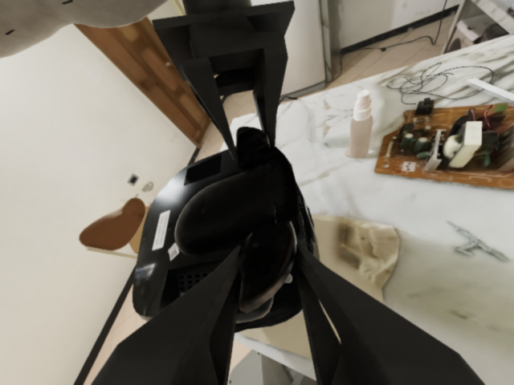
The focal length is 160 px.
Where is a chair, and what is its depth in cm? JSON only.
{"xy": [118, 231], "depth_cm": 113.6}
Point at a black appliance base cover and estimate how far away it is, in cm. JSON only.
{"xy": [206, 189], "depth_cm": 16.4}
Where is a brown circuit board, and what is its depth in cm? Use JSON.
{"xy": [453, 154], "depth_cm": 22.3}
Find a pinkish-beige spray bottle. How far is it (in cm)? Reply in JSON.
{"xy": [357, 139], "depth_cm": 27.6}
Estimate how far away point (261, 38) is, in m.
0.12
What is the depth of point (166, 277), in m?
0.13
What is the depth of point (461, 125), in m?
0.23
